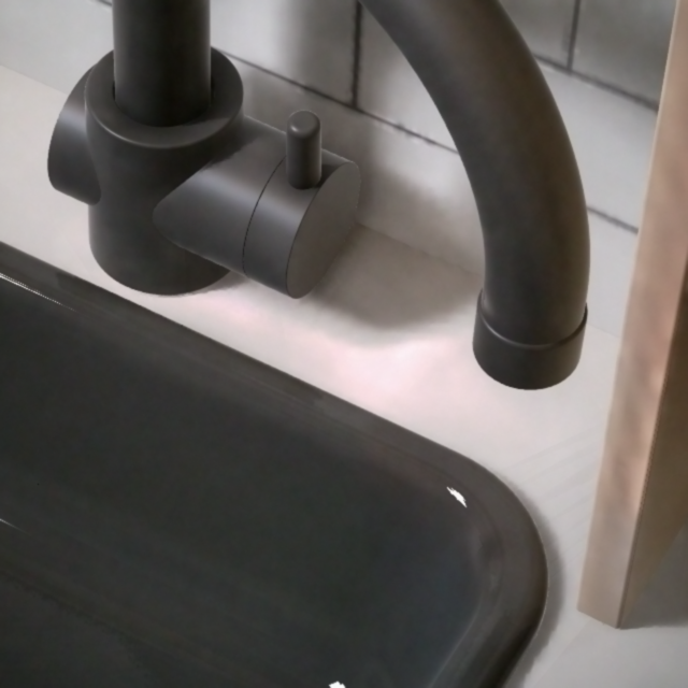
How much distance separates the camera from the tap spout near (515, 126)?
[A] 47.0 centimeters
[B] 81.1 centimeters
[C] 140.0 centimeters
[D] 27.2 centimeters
A

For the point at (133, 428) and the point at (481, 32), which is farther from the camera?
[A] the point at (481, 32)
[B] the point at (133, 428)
B

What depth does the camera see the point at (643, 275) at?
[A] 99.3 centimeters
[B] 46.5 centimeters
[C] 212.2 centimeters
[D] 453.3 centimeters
B

